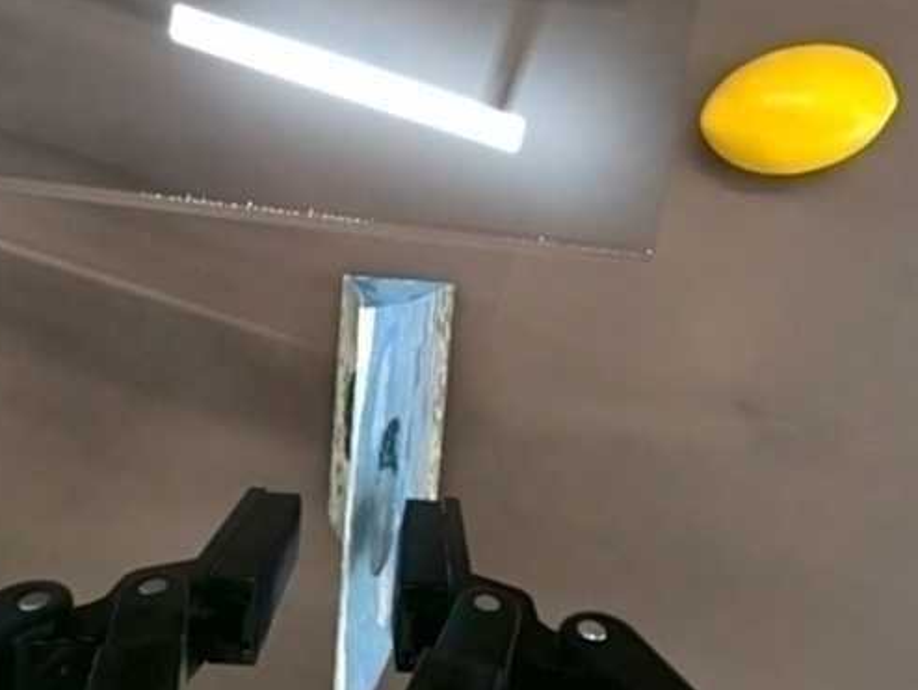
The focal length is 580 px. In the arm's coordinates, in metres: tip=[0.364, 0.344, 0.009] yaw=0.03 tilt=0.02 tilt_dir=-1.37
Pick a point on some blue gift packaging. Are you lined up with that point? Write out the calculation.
Blue gift packaging: at (406, 426)
Spot straight below the gripper: (371, 437)
Error right in the picture ≈ 0.014 m
Error up in the picture ≈ 0.022 m
Picture right, in the arm's axes = (cos(yaw), sin(yaw)) = (cos(0.03), sin(0.03)) = (1.000, 0.030)
Picture up, in the arm's axes = (-sin(yaw), cos(yaw)) = (-0.030, 1.000)
Move = error right × picture right + error up × picture up = 0.014 × (1.000, 0.030) + 0.022 × (-0.030, 1.000) = (0.013, 0.022) m
Goal = tip + move = (0.364, 0.344) + (0.013, 0.022) = (0.377, 0.366) m
Length of the move = √(0.013² + 0.022²) = 0.026 m
Lined up (within 0.02 m)? 0.026 ≥ 0.02, so no
